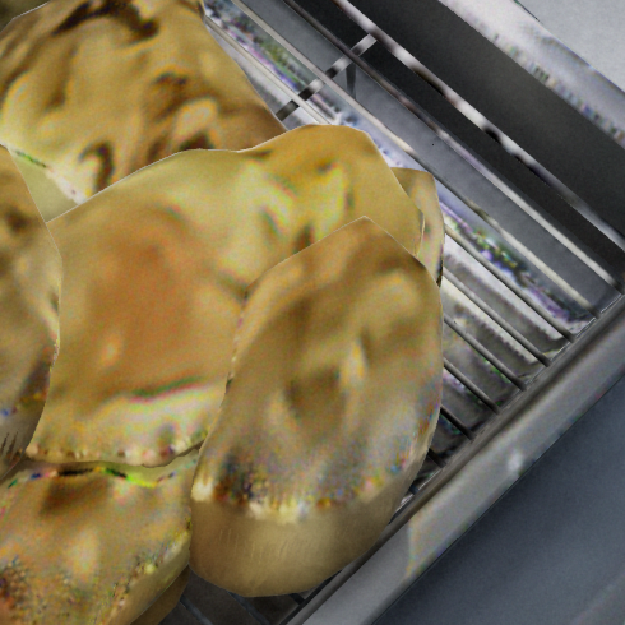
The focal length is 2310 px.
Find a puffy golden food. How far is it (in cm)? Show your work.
Location: (336, 304)
Edges: (273, 595), (378, 224)
Apparent size = √((378 - 273)² + (595 - 224)²) = 386 px
Real size ≈ 9.8 cm
Distance = focal length × real size / apparent size = 2310 × 9.8 / 386 = 58.6 cm
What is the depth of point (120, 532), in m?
0.571
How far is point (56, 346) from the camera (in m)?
0.565
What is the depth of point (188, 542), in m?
0.579
